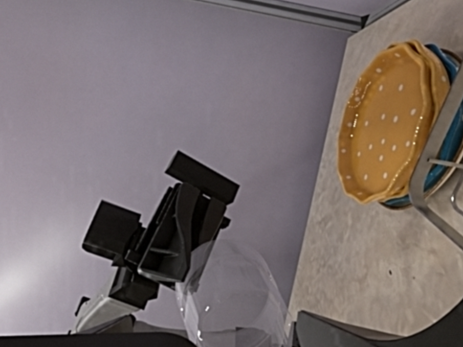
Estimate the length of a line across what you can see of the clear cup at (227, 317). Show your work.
Actual size ≈ 6.5 cm
Edge pixels: (188, 336), (279, 293)
Size in the image = √((279 - 188)² + (336 - 293)²) = 101 px
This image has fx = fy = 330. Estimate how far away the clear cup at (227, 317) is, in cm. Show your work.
Distance from the camera = focal length · actual size / size in the image = 330 · 6.5 / 101 = 21.2 cm
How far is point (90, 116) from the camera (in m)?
0.812
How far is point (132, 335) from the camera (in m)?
0.038
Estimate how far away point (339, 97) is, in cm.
72.5
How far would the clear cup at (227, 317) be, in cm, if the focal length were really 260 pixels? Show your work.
Distance from the camera = focal length · actual size / size in the image = 260 · 6.5 / 101 = 16.7 cm
